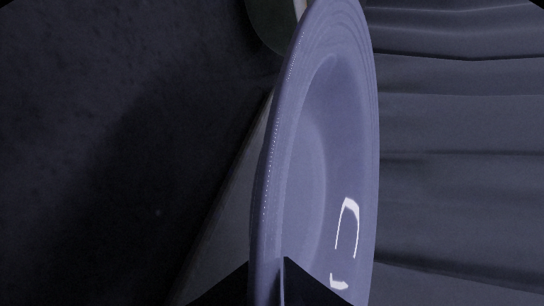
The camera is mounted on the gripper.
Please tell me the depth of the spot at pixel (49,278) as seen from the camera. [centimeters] Maybe 12.9 cm.
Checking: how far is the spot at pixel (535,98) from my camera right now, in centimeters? It's roughly 55.0 cm from the lens.
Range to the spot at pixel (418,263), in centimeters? Depth: 45.9 cm.
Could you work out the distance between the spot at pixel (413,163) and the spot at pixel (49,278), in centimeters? Just about 56.4 cm.
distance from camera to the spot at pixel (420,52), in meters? The camera is 0.786 m from the spot at pixel (420,52).
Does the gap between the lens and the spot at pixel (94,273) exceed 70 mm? yep
